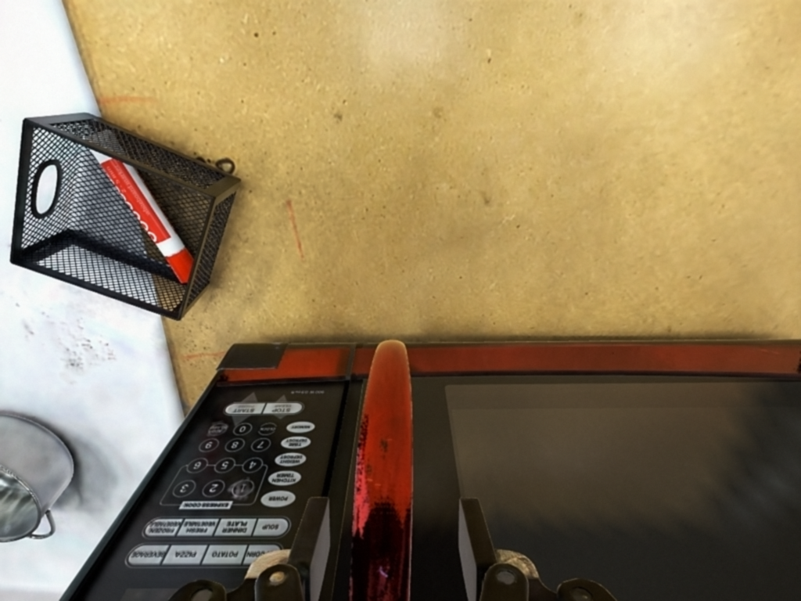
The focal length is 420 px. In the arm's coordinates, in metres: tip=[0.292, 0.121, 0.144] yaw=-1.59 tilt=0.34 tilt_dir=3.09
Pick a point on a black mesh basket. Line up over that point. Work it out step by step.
Black mesh basket: at (192, 289)
Going straight down, the gripper lands at: (398, 350)
Gap right in the image: about -0.150 m
Gap up in the image: about 0.022 m
Image right, in the arm's axes = (cos(yaw), sin(yaw)) = (cos(-1.59), sin(-1.59)) = (-0.019, -1.000)
Image up, in the arm's axes = (-sin(yaw), cos(yaw)) = (1.000, -0.019)
Move = gap right * image right + gap up * image up = -0.150 * (-0.019, -1.000) + 0.022 * (1.000, -0.019) = (0.025, 0.150) m
Goal = tip + move = (0.292, 0.121) + (0.025, 0.150) = (0.317, 0.271) m
Length of the move = sqrt(0.025^2 + 0.150^2) = 0.152 m
Lined up already (within 0.02 m)? 0.152 >= 0.02, so no
